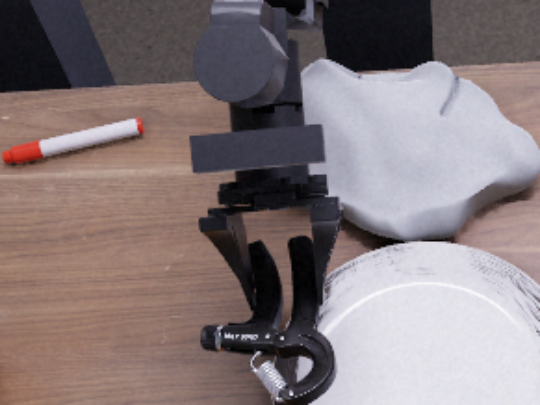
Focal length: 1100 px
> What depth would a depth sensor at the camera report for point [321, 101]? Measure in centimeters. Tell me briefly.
Maybe 103.2 centimetres.
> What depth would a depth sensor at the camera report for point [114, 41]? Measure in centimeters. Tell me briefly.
Maybe 240.8 centimetres.
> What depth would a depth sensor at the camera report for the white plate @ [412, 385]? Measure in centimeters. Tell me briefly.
Maybe 92.9 centimetres.
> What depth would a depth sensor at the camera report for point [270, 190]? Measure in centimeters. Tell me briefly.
Maybe 78.9 centimetres.
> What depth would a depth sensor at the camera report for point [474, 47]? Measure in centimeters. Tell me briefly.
Maybe 224.4 centimetres.
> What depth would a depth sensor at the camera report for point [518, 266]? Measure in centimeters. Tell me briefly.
Maybe 97.9 centimetres.
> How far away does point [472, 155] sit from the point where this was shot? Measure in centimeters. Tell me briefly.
99.8 centimetres from the camera.
